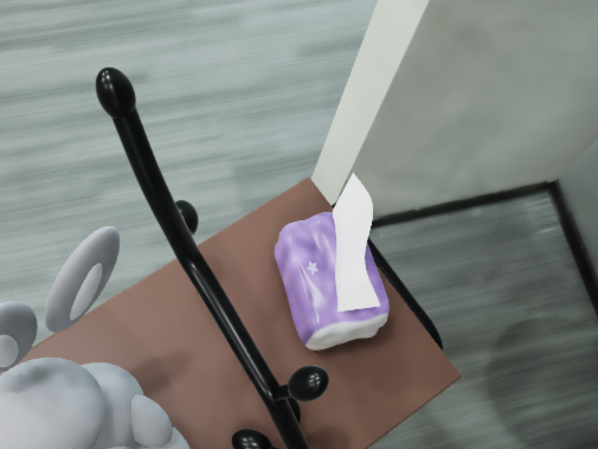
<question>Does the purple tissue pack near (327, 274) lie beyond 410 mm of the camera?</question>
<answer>Yep</answer>
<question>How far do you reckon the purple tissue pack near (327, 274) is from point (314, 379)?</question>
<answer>~208 mm</answer>
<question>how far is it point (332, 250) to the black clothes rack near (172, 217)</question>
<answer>~224 mm</answer>
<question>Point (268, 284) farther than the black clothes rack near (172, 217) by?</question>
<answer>~230 mm</answer>
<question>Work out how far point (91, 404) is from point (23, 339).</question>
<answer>~105 mm</answer>
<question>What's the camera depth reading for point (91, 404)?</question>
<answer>~746 mm</answer>
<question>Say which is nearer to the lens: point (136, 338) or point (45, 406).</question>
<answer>Point (45, 406)</answer>
